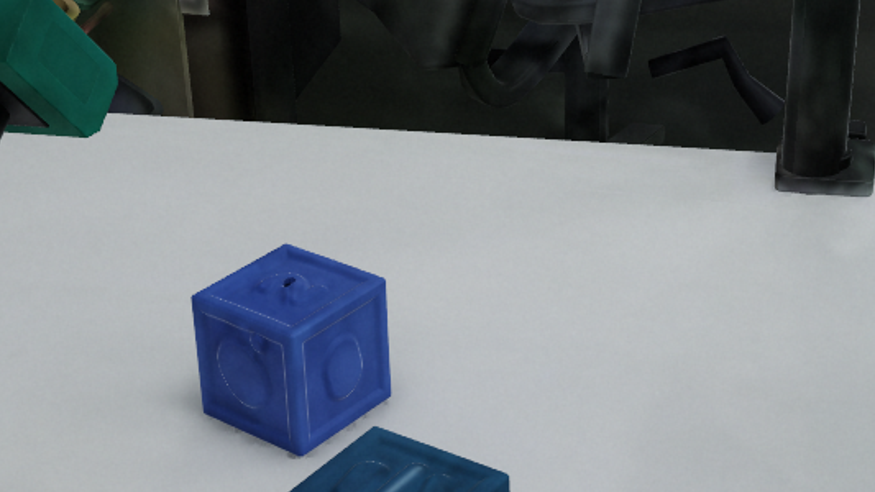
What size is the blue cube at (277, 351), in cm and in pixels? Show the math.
Actual size ≈ 7.4 cm
Edge pixels: (197, 360), (388, 340)
Size in the image = √((388 - 197)² + (360 - 340)²) = 192 px
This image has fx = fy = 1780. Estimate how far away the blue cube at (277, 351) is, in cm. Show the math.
Depth = focal length × actual size / size in the image = 1780 × 7.4 / 192 = 68.6 cm
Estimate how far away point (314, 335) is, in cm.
65.2
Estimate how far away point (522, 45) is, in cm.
210.1
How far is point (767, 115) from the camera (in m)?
2.13
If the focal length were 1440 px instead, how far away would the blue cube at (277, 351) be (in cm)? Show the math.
Depth = focal length × actual size / size in the image = 1440 × 7.4 / 192 = 55.5 cm
